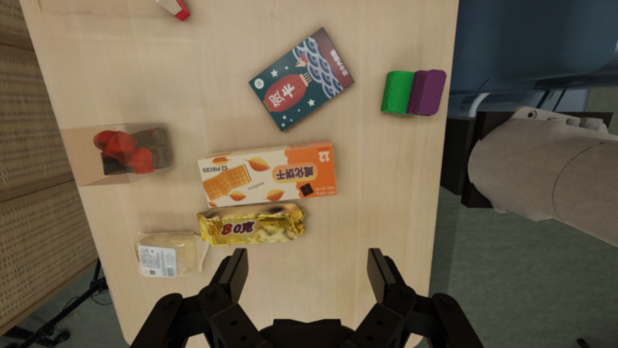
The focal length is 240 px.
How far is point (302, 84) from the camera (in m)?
0.40
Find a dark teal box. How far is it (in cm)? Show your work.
Location: (306, 79)
Edges: (263, 105), (338, 54)
Apparent size = √((338 - 263)² + (105 - 54)²) = 91 px
True size ≈ 14.6 cm
Distance = focal length × true size / apparent size = 240 × 14.6 / 91 = 38.5 cm
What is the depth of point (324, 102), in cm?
40.1
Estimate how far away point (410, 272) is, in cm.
50.5
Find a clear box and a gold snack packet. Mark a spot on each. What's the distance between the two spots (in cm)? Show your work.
Clear box: at (96, 156), depth ≈ 33.4 cm
Gold snack packet: at (237, 230), depth ≈ 43.3 cm
Difference across the image ≈ 20.9 cm
Depth difference = 43.3 - 33.4 = 9.9 cm
Total distance = √(difference across the image² + depth difference²) = √(20.9² + 9.9²) = 23.1 cm
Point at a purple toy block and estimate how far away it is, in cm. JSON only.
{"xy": [423, 103], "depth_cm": 34.0}
